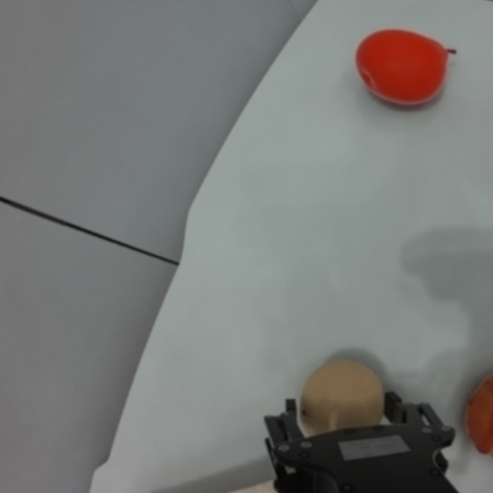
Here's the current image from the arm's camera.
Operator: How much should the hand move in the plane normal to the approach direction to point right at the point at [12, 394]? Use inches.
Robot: 12.0 in to the left / 1.1 in down
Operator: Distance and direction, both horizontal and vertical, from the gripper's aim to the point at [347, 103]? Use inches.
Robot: 1.1 in to the right / 10.3 in up
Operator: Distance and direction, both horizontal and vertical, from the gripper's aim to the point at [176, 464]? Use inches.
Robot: 5.8 in to the left / 4.3 in down
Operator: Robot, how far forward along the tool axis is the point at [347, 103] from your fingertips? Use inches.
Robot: Roughly 3.0 in
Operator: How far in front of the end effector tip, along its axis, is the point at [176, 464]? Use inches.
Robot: Roughly 3.0 in
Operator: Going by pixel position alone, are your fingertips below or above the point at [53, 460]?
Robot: Above
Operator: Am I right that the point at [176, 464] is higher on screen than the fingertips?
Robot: No
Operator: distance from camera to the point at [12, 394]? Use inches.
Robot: Roughly 8.2 in
